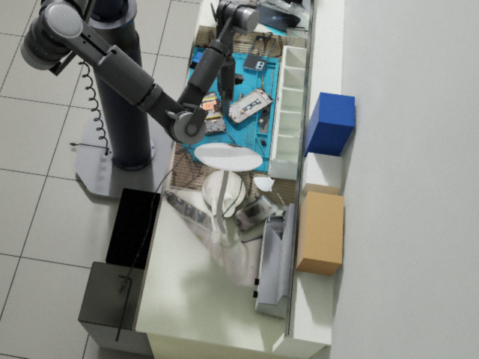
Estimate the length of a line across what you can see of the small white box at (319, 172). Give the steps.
Actual size: about 9.4 cm
Edge pixels: (303, 172), (341, 174)
Size in the image = sqrt((341 - 303)^2 + (174 - 172)^2) = 38 px
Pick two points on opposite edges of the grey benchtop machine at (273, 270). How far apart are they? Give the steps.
Actual size: about 26.8 cm
Edge pixels: (270, 314), (278, 215)
Size in the image = sqrt((278 - 270)^2 + (314 - 215)^2) = 99 px
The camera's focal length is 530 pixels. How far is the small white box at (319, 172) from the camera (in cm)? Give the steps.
Distance from the camera = focal length * actual size / size in the image = 530 * 9.4 / 38 = 131.1 cm
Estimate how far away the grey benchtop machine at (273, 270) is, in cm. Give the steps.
Distance from the camera = focal length * actual size / size in the image = 530 * 26.8 / 99 = 143.5 cm
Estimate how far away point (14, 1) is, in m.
2.957
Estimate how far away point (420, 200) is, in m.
0.786
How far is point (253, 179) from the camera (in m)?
1.619
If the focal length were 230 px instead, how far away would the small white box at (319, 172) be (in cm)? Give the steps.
Distance from the camera = focal length * actual size / size in the image = 230 * 9.4 / 38 = 56.9 cm
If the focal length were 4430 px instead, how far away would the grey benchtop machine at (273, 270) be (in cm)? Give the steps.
Distance from the camera = focal length * actual size / size in the image = 4430 * 26.8 / 99 = 1199.2 cm
